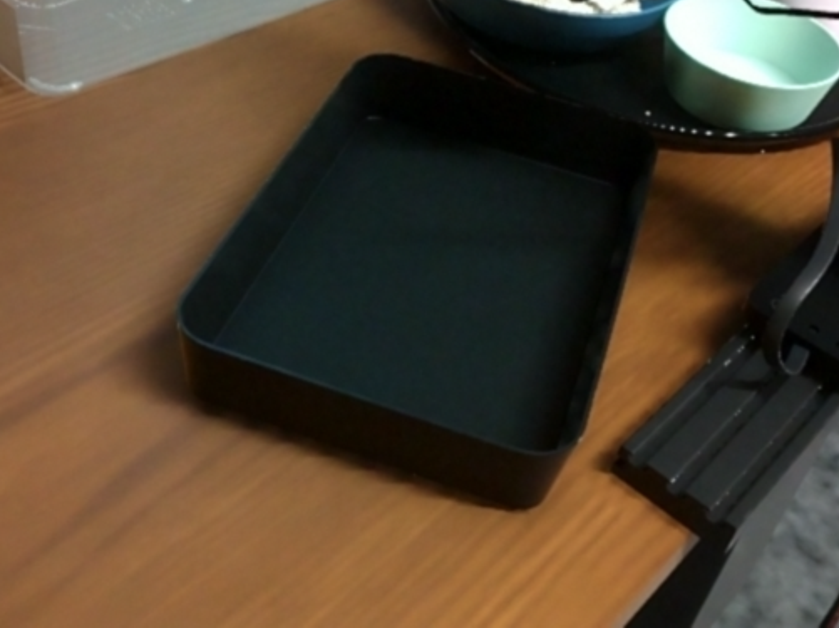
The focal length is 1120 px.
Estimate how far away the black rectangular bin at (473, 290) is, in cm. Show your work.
Actual size ≈ 18.9 cm
Edge pixels: (247, 206), (612, 327)
Size in the image = √((612 − 247)² + (327 − 206)²) = 385 px
Distance from the camera = focal length × actual size ÷ size in the image = 1120 × 18.9 ÷ 385 = 55.0 cm
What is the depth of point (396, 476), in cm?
49.3
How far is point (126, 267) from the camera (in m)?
0.573
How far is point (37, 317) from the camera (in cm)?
53.8
